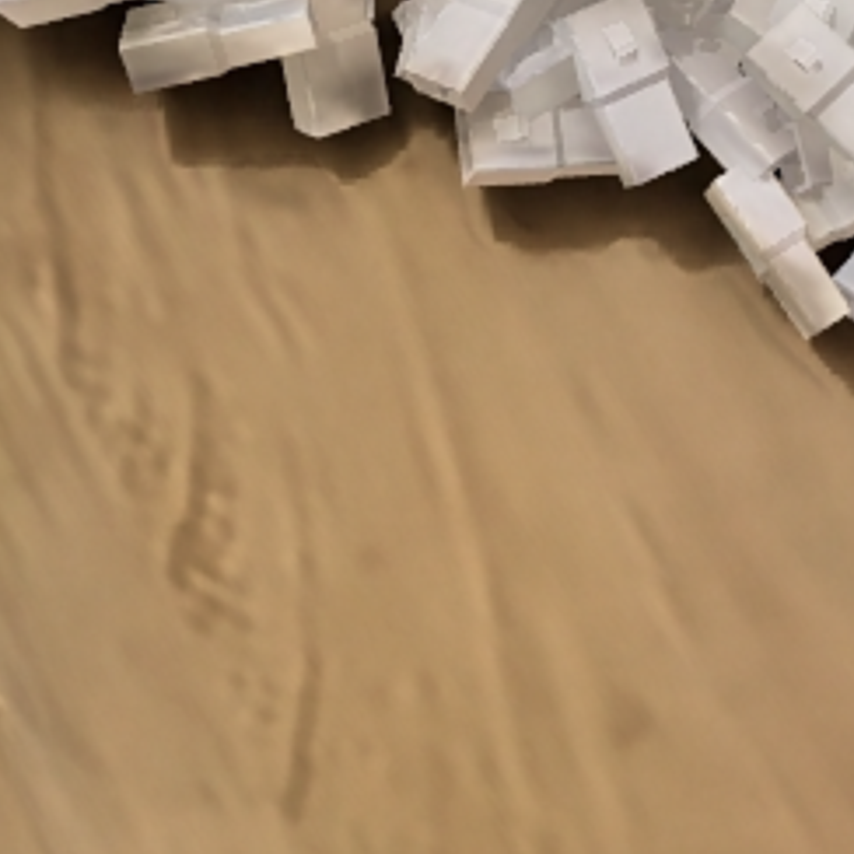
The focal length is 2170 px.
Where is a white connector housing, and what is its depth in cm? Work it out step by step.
Location: (180, 54)
Edges: (119, 54), (311, 11)
Size in the image = √((311 − 119)² + (54 − 11)²) = 197 px
True size ≈ 2.9 cm
Distance from the camera = focal length × true size ÷ size in the image = 2170 × 2.9 ÷ 197 = 31.9 cm
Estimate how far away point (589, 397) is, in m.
0.33
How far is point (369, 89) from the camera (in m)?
0.33
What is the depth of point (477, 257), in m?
0.34
